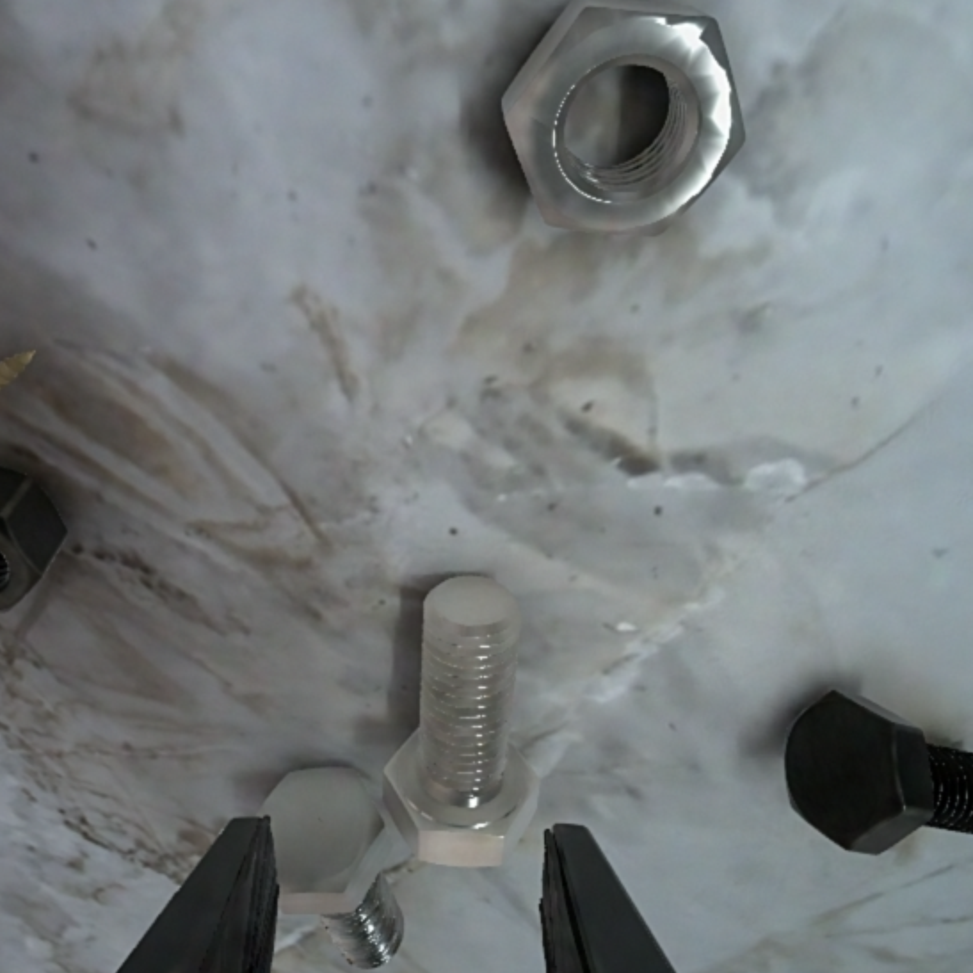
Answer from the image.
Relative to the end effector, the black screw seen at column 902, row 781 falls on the right.
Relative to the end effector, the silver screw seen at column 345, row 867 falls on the left.
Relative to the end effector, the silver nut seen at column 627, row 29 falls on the right.
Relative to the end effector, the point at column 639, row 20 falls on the right.
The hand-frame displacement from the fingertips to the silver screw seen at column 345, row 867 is 1.2 centimetres to the left, 4.7 centimetres down and 3.6 centimetres forward.
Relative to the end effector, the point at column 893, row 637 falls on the right.
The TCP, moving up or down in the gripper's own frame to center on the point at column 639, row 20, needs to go 8.7 centimetres up.
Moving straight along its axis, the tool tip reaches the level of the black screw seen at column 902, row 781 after 3.2 centimetres.
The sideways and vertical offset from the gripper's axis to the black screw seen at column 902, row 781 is 7.4 centimetres to the right and 1.7 centimetres down.
